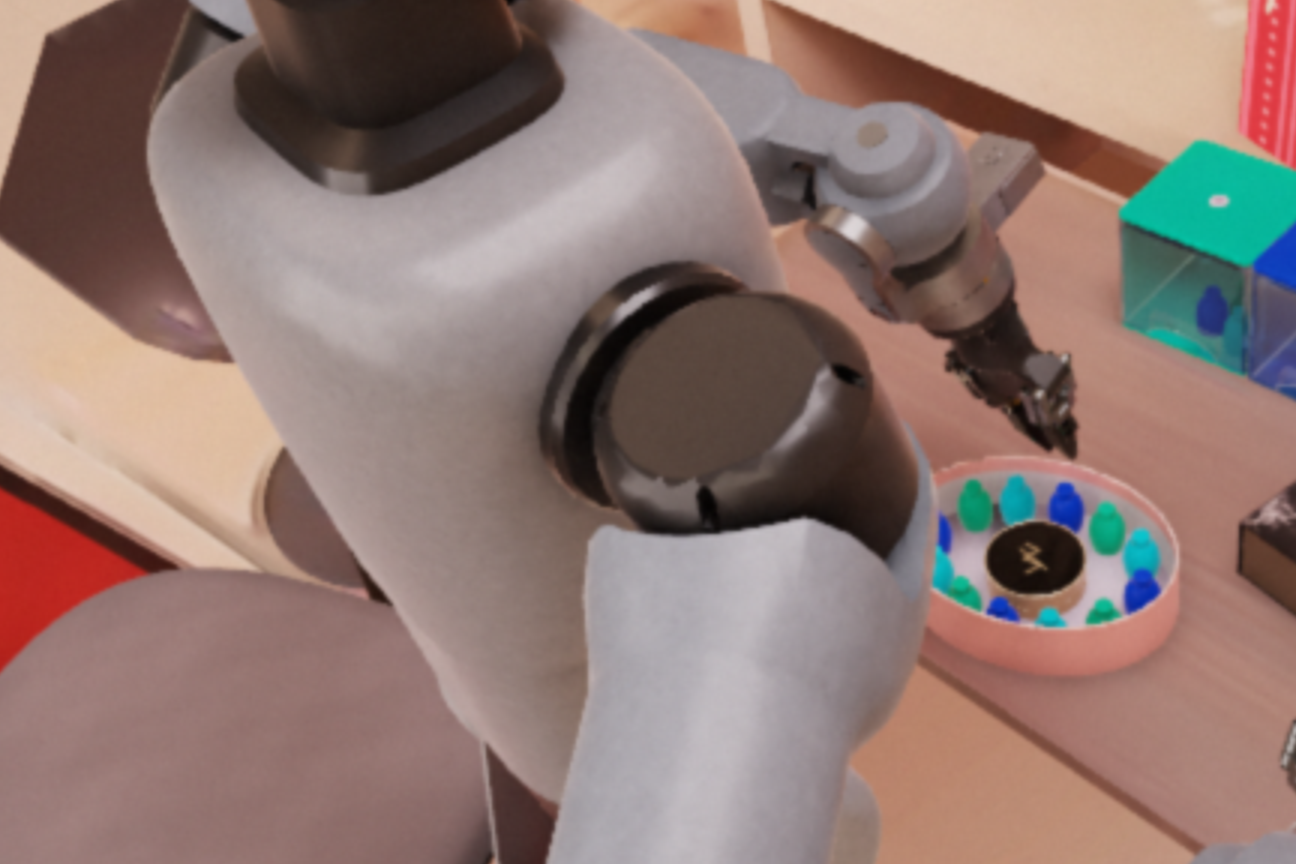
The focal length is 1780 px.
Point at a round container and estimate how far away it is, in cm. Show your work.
Position in the image: (1030, 571)
Endpoints: (987, 575), (1085, 563)
Size in the image = √((1085 - 987)² + (575 - 563)²) = 99 px
Real size ≈ 7.0 cm
Distance = focal length · real size / size in the image = 1780 · 7.0 / 99 = 125.9 cm
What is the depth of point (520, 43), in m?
0.691
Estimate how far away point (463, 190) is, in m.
0.653
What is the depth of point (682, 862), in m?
0.514
